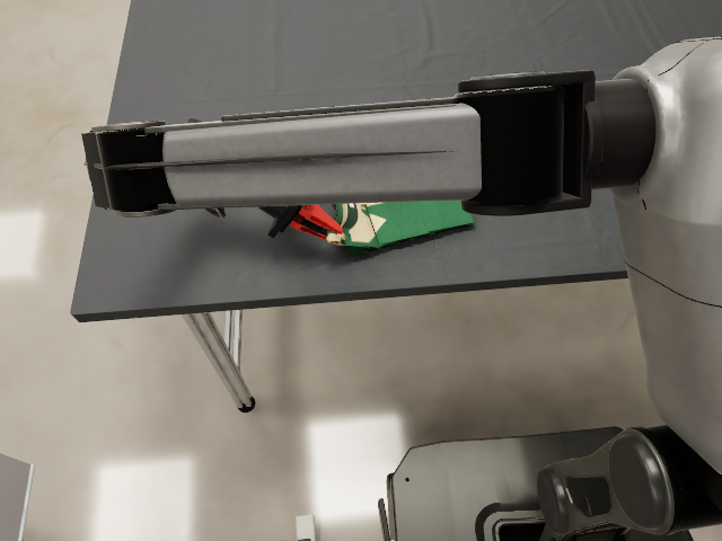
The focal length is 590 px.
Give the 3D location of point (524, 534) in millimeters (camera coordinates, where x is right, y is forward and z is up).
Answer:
(361, 1301, -585)

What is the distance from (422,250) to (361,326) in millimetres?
963

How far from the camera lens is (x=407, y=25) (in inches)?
48.51

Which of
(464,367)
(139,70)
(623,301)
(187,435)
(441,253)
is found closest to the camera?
(441,253)

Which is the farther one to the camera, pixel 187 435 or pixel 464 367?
pixel 464 367

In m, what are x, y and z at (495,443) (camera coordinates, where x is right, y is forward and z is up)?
(0.315, 1.373, -0.405)

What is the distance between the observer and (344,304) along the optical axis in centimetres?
193.5

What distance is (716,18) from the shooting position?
49.35 inches

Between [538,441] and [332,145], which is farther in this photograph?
[538,441]

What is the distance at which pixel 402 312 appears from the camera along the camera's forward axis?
192.4 centimetres

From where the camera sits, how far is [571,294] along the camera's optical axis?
6.440 feet

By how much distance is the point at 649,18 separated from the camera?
4.105ft

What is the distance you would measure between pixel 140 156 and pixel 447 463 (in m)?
1.069

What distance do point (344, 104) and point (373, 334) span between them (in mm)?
929

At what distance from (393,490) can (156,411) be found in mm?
809

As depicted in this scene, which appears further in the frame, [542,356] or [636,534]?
[542,356]

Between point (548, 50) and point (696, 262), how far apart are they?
86.5 cm

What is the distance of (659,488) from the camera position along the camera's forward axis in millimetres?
614

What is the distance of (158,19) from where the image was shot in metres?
1.232

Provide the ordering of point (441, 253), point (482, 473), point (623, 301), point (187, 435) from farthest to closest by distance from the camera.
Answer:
1. point (623, 301)
2. point (187, 435)
3. point (482, 473)
4. point (441, 253)

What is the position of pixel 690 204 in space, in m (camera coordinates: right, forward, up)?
(0.253, 0.451, 0.051)

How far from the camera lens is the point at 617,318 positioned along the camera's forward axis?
1.923 m

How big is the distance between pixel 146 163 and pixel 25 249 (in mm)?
1777
